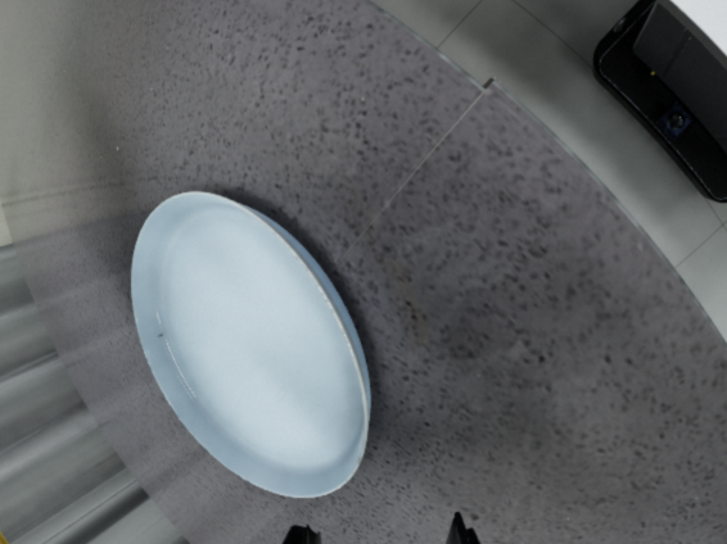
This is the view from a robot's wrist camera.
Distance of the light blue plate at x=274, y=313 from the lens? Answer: about 6.9 inches
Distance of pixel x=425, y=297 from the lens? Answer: about 5.7 inches
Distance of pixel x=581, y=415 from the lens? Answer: about 5.1 inches
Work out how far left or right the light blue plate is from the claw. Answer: left 2.1 inches
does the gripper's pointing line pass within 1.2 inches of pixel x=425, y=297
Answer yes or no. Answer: no
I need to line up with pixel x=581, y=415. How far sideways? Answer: right 2.8 inches
